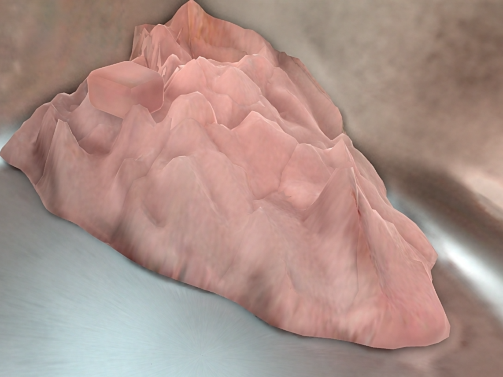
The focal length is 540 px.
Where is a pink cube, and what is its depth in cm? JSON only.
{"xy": [105, 93], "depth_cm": 13.3}
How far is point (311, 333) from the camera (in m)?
0.121
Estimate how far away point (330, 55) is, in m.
0.182
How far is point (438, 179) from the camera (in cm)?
17.0
